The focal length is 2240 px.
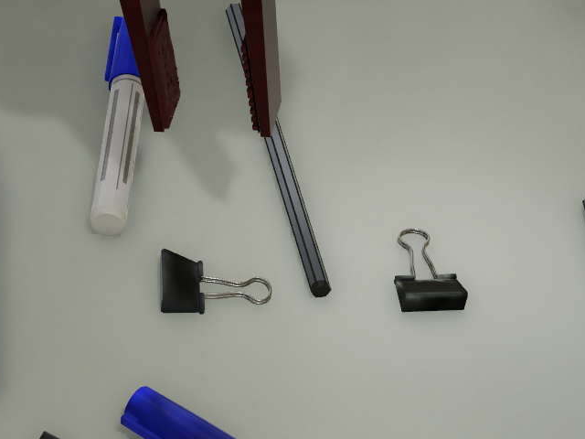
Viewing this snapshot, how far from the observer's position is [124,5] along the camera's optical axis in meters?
0.82

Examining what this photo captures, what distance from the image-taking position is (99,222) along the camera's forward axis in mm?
912

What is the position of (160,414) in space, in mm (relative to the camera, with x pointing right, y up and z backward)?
(-49, -73, -835)

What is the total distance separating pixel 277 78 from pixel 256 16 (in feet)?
0.15

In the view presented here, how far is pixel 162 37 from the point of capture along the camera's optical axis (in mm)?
846

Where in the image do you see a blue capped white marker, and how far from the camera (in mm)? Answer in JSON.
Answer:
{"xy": [120, 112], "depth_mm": 948}

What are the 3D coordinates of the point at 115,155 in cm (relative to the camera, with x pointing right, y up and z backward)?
(-7.3, 2.7, -93.0)

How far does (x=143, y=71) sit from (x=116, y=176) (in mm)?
87

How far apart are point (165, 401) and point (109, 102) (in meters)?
0.17

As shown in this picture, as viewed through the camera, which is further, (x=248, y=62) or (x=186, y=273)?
(x=186, y=273)

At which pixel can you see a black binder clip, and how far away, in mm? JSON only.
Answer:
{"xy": [188, 296], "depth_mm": 894}

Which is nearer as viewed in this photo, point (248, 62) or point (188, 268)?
point (248, 62)

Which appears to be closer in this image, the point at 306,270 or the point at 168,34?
the point at 168,34

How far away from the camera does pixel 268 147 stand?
3.157 ft

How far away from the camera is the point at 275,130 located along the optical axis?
0.97m

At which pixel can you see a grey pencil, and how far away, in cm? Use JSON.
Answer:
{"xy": [318, 277], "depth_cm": 90.8}

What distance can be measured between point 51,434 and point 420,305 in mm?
167

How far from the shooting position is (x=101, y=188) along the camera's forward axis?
0.92 metres

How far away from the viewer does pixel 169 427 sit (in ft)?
2.73

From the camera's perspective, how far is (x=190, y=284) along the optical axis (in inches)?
35.42
